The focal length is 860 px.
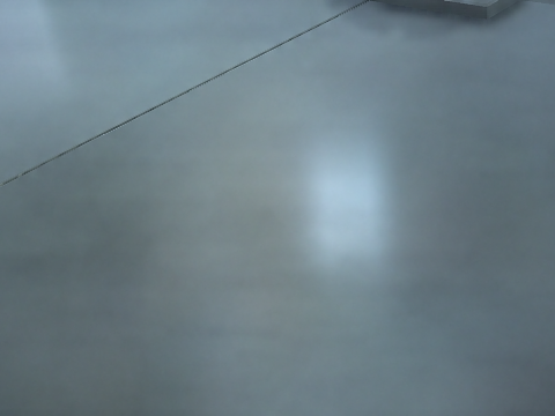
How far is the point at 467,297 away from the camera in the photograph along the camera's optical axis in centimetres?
9.6

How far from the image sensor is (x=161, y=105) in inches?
5.98

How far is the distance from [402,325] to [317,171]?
0.04 metres

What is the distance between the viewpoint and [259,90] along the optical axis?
153 millimetres

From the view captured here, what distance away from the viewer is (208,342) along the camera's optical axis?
95mm

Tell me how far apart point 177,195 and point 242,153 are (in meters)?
0.01

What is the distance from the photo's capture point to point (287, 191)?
12.1 cm

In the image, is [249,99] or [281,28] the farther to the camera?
[281,28]

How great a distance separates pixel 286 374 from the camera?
3.50 inches

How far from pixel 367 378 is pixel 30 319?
4.1cm

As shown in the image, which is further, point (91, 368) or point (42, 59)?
point (42, 59)

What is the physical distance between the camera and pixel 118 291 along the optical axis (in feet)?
0.34

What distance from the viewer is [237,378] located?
3.52 inches

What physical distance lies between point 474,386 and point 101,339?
0.136ft

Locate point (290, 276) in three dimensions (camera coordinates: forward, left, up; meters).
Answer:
(0.104, -0.002, -0.008)

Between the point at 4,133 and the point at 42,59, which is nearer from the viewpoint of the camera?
the point at 4,133

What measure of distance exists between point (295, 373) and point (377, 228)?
2.8 centimetres

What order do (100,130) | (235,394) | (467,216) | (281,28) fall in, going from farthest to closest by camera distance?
1. (281,28)
2. (100,130)
3. (467,216)
4. (235,394)

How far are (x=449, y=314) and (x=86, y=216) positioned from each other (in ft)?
0.18

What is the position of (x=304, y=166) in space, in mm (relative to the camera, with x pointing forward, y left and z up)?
(127, -4, 6)

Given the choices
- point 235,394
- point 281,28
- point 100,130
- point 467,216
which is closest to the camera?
point 235,394

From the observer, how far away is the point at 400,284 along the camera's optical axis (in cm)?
10.0

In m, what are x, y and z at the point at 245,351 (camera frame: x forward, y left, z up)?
(0.093, 0.003, -0.015)
